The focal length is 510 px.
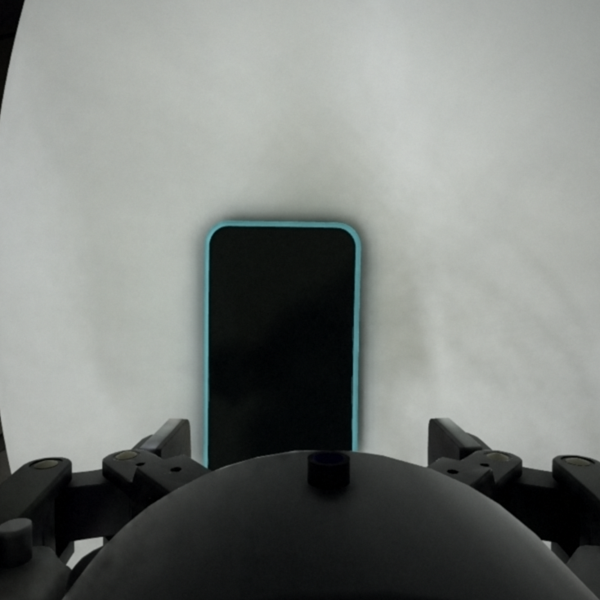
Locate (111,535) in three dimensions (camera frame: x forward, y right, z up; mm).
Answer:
(130, -48, -60)

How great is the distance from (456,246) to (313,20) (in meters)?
0.124

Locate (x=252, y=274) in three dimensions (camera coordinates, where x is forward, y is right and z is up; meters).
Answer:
(0.229, -0.022, 0.012)

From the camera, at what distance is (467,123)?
9.23 inches

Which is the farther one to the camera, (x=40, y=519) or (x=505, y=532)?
(x=40, y=519)

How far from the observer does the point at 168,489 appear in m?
0.104

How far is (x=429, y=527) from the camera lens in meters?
0.044

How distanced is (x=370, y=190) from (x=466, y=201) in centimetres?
4.5

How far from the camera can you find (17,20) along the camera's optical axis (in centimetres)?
97.3

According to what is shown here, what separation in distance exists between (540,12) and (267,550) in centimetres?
26.9

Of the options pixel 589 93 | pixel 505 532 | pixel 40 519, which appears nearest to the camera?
pixel 505 532

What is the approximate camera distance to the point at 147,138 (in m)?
0.239

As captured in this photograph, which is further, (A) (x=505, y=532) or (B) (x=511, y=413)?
(B) (x=511, y=413)

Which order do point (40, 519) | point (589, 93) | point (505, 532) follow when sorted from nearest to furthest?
point (505, 532) < point (40, 519) < point (589, 93)

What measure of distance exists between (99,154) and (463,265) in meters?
0.179

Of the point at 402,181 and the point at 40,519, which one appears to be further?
the point at 402,181

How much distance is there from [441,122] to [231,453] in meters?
0.180

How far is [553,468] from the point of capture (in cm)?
13.0

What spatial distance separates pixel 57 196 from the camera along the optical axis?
241 millimetres

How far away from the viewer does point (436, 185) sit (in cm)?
23.6

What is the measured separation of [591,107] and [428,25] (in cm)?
8.4

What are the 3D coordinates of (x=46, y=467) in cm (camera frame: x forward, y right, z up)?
(12.7, -6.4, -4.2)

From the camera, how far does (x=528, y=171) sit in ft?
0.769
